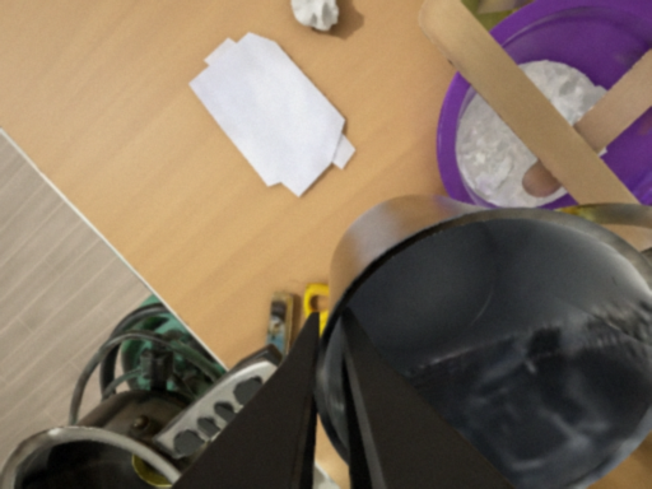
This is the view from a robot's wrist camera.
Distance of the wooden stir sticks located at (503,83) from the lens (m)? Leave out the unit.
0.181

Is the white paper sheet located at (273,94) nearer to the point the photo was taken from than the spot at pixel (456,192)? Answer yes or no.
no

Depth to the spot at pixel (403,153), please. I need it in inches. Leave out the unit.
9.9

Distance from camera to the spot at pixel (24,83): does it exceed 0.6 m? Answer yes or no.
no

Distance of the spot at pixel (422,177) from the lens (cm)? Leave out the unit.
25.5

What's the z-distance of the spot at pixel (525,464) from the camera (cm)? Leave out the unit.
10.3

